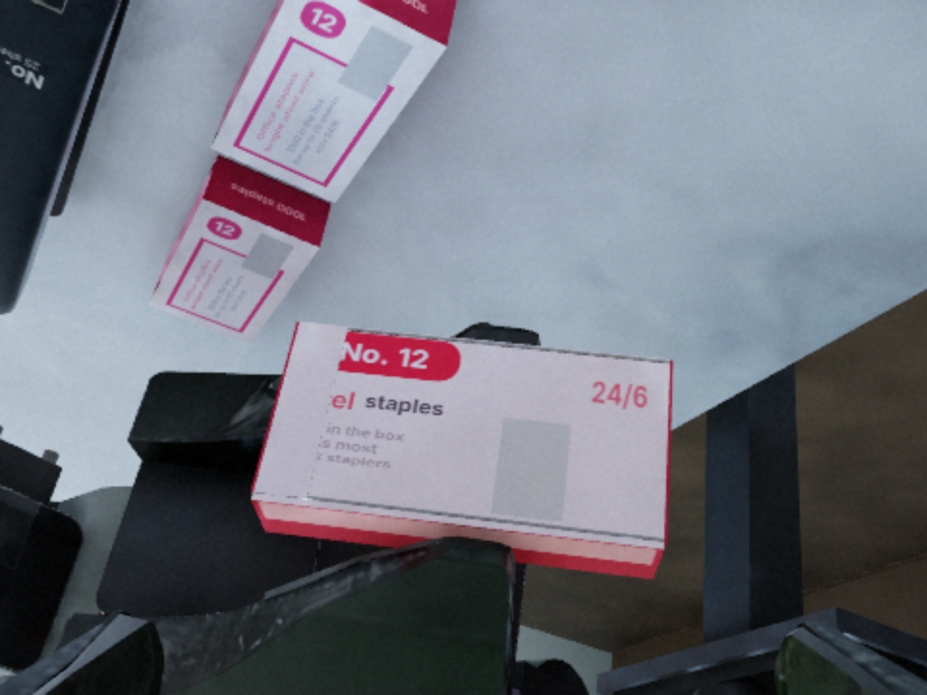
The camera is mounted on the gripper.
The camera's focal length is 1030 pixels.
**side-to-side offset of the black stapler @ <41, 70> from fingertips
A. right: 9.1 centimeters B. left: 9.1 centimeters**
B

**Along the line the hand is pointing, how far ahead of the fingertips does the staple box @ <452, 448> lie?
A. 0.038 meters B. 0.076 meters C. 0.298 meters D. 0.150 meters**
A

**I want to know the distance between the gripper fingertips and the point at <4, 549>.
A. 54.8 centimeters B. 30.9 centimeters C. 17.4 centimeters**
C

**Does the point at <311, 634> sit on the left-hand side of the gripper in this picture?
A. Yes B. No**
A

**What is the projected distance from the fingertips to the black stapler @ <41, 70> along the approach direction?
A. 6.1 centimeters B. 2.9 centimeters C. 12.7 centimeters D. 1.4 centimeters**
C

